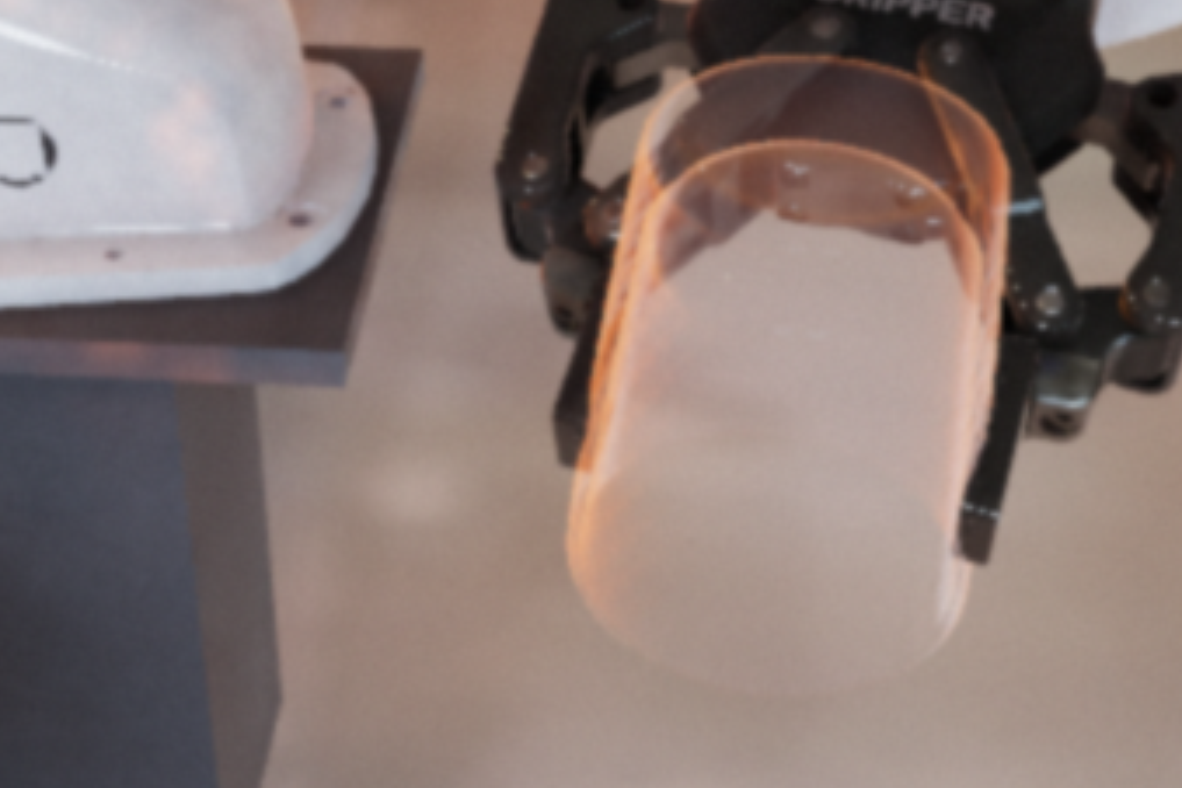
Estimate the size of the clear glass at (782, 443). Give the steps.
Physical span ≈ 11.3 cm
Endpoints: (751, 693), (830, 59)
Span in pixels = √((830 − 751)² + (693 − 59)²) = 639 px
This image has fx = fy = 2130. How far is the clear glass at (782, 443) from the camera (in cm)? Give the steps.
Distance from the camera = focal length × physical span / span in pixels = 2130 × 11.3 / 639 = 37.7 cm
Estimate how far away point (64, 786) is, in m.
0.759
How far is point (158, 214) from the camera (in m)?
0.626
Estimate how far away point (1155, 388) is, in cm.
40.4
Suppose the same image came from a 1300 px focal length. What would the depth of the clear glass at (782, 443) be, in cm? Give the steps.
Distance from the camera = focal length × physical span / span in pixels = 1300 × 11.3 / 639 = 23.0 cm
